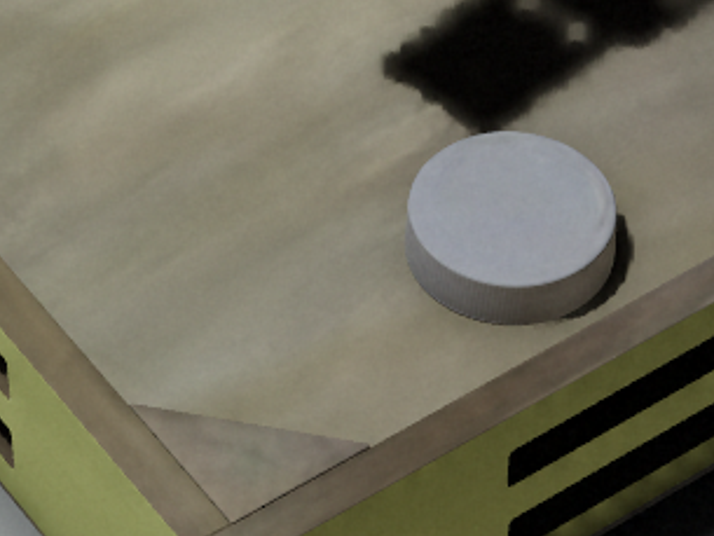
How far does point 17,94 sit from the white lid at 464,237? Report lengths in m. 0.099 meters
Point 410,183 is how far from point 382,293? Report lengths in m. 0.029 meters
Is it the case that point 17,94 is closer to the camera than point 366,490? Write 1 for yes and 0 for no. 0
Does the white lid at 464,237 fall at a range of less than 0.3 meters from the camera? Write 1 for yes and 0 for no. 0
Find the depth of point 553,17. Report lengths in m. 0.770 meters
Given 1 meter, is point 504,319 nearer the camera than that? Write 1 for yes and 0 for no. 1
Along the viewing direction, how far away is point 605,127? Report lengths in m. 0.750 meters
